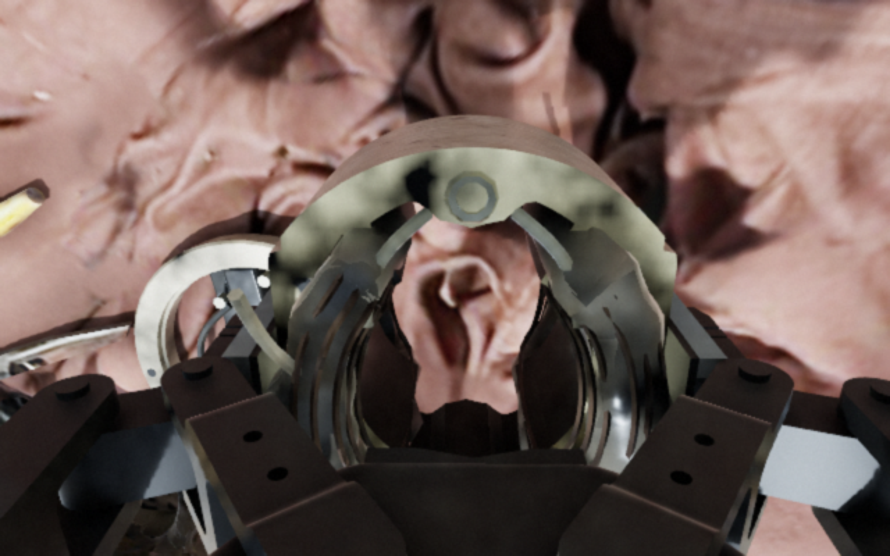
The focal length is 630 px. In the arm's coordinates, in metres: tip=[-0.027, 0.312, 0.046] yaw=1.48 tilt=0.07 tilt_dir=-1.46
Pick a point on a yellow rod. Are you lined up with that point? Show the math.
Yellow rod: pixel (20, 209)
Where the gripper would land: (480, 221)
Gap right in the picture ≈ -0.171 m
Gap up in the picture ≈ 0.004 m
Picture right, in the arm's axes = (cos(yaw), sin(yaw)) = (cos(1.48), sin(1.48)) = (0.091, 0.996)
Picture up, in the arm's axes = (-sin(yaw), cos(yaw)) = (-0.996, 0.091)
Move = gap right · picture right + gap up · picture up = -0.171 · (0.091, 0.996) + 0.004 · (-0.996, 0.091) = (-0.020, -0.170) m
New position = tip + move = (-0.027, 0.312) + (-0.020, -0.170) = (-0.047, 0.142) m
Length of the move = √((-0.020)² + (-0.170)²) = 0.171 m
Lined up (within 0.02 m)? 0.171 ≥ 0.02, so no
